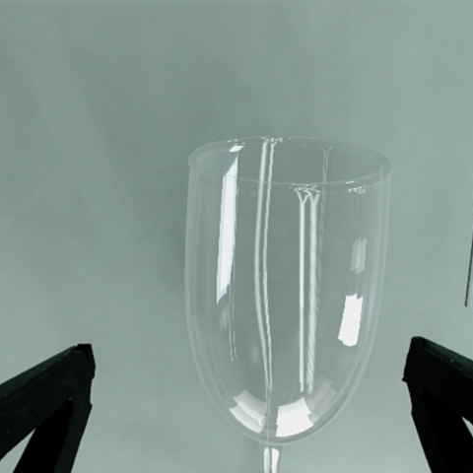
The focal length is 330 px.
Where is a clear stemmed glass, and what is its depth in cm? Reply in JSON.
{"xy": [271, 317], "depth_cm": 7.2}
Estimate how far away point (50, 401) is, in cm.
7.4
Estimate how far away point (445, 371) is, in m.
0.07
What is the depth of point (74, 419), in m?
0.08
